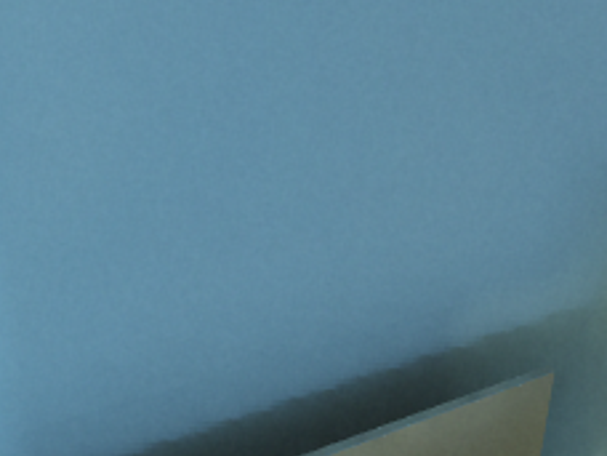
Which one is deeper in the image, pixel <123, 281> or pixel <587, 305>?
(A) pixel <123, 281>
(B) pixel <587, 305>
B
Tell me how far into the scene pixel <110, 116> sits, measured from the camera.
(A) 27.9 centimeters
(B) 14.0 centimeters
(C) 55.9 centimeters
A
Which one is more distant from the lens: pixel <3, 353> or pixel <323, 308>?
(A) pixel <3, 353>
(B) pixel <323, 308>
B
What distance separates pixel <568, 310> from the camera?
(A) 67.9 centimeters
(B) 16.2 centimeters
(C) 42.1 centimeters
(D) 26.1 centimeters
C
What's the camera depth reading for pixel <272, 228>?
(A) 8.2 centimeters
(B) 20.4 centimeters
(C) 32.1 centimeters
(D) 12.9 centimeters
C
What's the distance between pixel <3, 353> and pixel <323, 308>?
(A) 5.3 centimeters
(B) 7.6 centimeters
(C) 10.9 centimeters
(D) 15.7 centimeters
C
